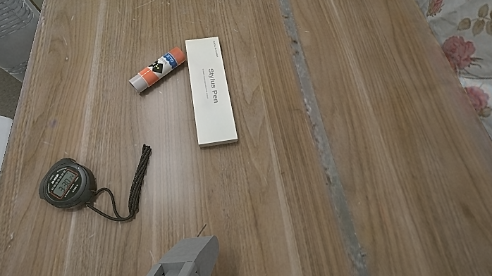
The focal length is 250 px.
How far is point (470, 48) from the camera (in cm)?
40.5
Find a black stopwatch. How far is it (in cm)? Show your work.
Location: (72, 177)
Edge pixels: (47, 172), (91, 200)
Size in pixels = sqrt((91 - 47)^2 + (200 - 172)^2) = 52 px
Physical size ≈ 7.1 cm
Depth = focal length * physical size / size in pixels = 250 * 7.1 / 52 = 34.1 cm
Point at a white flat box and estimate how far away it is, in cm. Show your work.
Location: (214, 96)
Edge pixels: (191, 94), (228, 88)
Size in pixels = sqrt((228 - 191)^2 + (94 - 88)^2) = 37 px
Physical size ≈ 5.8 cm
Depth = focal length * physical size / size in pixels = 250 * 5.8 / 37 = 39.2 cm
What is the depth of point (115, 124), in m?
0.380
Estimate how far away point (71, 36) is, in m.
0.442
